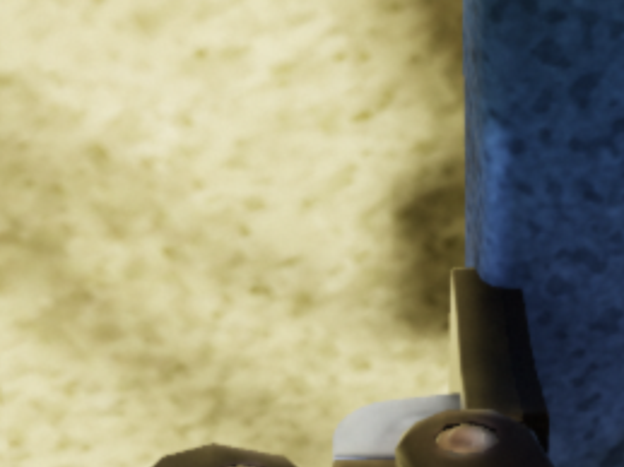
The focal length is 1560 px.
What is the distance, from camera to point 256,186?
0.238 meters

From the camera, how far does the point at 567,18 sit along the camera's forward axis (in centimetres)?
14.4

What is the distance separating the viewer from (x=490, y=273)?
0.161 m

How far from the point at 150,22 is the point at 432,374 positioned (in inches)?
3.03

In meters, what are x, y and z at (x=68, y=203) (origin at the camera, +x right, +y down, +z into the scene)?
(-0.037, -0.005, 0.240)

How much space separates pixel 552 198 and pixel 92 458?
0.137 meters

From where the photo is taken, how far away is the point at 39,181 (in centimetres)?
23.8

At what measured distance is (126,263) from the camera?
0.246 metres

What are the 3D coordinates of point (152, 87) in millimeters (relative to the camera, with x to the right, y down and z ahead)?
(-23, -21, 228)

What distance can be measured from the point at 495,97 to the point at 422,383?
0.117 meters

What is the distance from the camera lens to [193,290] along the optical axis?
0.249 meters

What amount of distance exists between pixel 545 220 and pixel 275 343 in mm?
105

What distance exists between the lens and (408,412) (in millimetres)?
142

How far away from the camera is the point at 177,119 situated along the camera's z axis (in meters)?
0.231

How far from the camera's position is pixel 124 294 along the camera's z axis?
25.0 cm

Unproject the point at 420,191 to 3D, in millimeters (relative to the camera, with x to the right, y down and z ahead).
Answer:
(17, -6, 238)

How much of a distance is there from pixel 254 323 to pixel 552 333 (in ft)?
0.315
